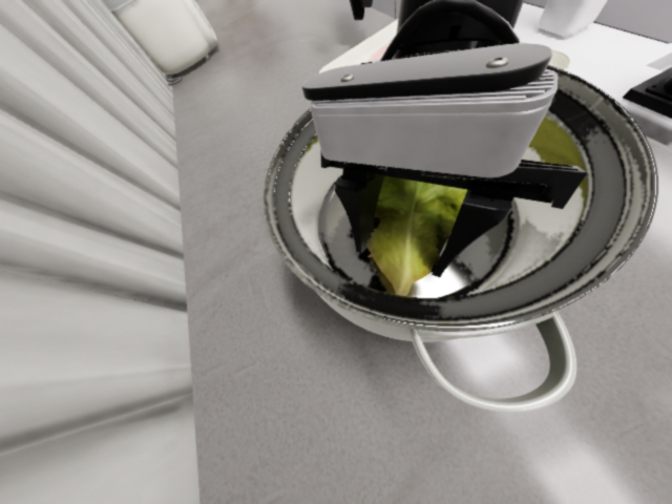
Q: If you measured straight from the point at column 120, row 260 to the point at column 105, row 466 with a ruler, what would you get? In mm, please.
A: 206
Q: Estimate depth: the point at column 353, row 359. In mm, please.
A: 226
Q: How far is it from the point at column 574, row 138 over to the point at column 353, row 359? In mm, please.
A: 258
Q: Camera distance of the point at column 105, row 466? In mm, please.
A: 166
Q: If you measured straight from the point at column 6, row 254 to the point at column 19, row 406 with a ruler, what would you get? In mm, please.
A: 126
